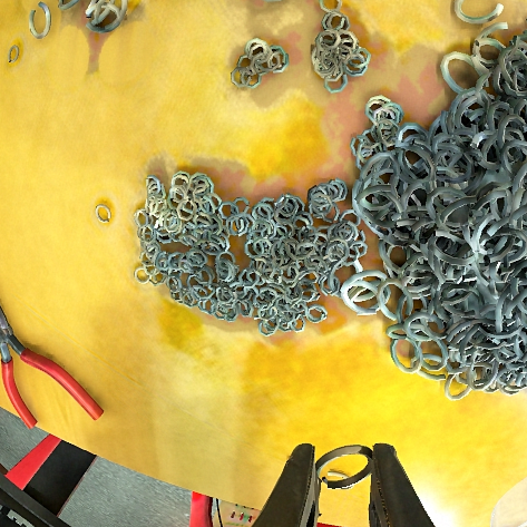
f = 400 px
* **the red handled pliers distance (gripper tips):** 8 inches
